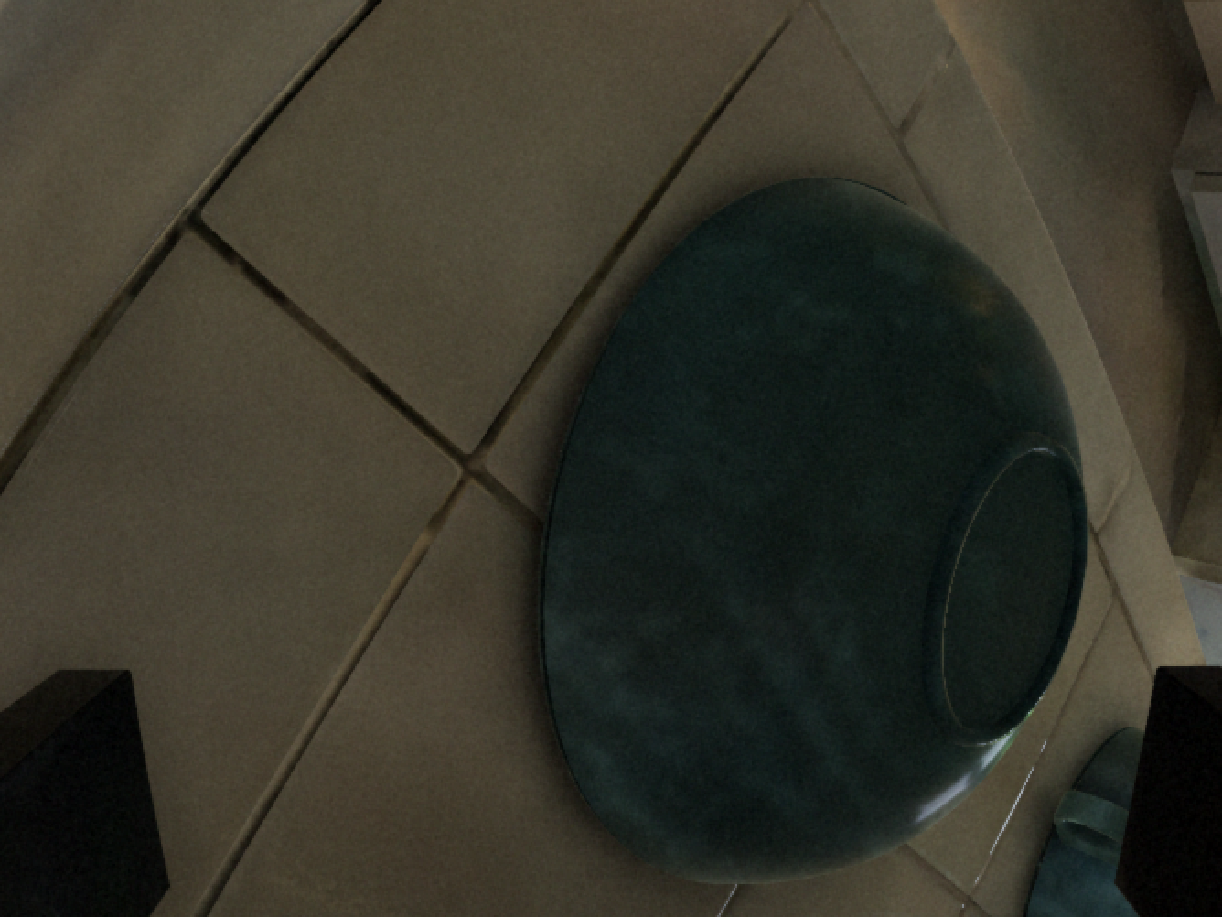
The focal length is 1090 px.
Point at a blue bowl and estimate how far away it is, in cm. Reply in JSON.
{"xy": [868, 595], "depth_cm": 16.1}
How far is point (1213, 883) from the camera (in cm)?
7.1
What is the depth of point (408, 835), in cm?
16.5
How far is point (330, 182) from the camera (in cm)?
13.4
